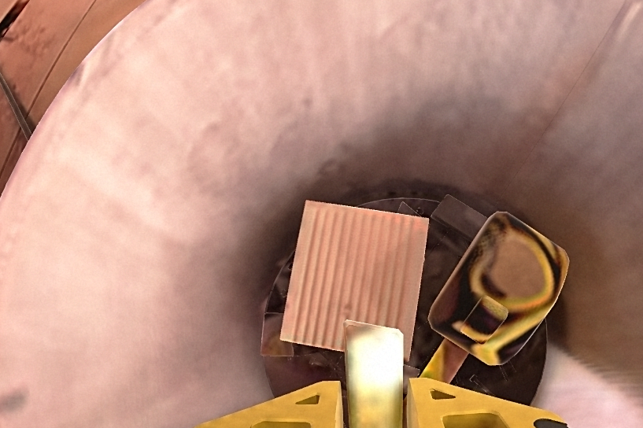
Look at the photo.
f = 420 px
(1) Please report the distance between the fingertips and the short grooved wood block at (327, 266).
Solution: 128 millimetres
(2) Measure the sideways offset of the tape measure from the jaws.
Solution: 54 millimetres to the right
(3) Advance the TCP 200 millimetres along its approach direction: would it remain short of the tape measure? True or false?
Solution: False
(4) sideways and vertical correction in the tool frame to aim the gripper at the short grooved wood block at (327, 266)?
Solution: 21 millimetres to the left; 32 millimetres down
